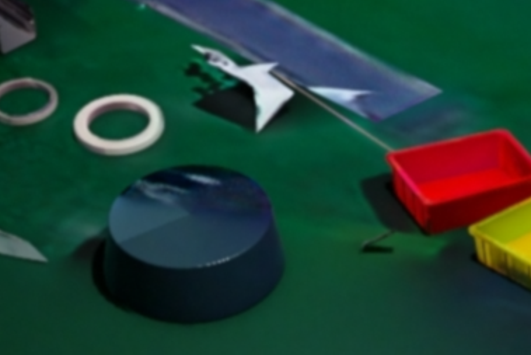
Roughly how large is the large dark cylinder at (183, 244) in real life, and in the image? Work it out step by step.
Actual size: about 19.5 cm
Edges: (106, 244), (282, 244)
Size in the image = 282 - 106 = 176 px
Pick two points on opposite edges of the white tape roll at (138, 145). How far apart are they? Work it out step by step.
Actual size: about 10.9 cm
Edges: (74, 124), (163, 124)
Size in the image = 163 - 74 = 89 px
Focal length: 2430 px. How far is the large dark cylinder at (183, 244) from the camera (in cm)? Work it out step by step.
Distance = focal length * actual size / size in the image = 2430 * 19.5 / 176 = 269.2 cm
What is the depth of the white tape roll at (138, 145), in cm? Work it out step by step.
Distance = focal length * actual size / size in the image = 2430 * 10.9 / 89 = 297.6 cm
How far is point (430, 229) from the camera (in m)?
2.73
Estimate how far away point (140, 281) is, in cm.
264.6
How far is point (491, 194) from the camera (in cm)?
271.9
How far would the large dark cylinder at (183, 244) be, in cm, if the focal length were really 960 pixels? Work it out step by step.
Distance = focal length * actual size / size in the image = 960 * 19.5 / 176 = 106.4 cm
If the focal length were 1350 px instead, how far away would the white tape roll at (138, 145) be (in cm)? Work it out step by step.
Distance = focal length * actual size / size in the image = 1350 * 10.9 / 89 = 165.3 cm
